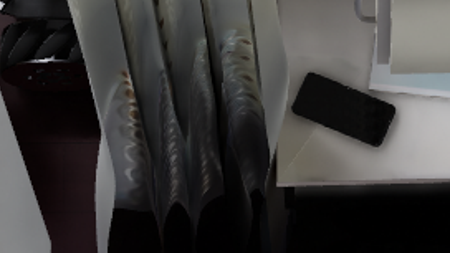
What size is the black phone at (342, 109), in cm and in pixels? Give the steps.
Physical size ≈ 14.5 cm
Edges: (299, 91), (388, 128)
Apparent size = sqrt((388 - 299)^2 + (128 - 91)^2) = 96 px
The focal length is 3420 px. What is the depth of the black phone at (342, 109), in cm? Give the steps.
Distance = focal length * physical size / apparent size = 3420 * 14.5 / 96 = 516.6 cm
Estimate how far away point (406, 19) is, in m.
4.323
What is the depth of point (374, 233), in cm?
541.4
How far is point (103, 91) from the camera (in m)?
5.069
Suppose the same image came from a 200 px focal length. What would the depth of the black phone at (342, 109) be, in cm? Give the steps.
Distance = focal length * physical size / apparent size = 200 * 14.5 / 96 = 30.2 cm
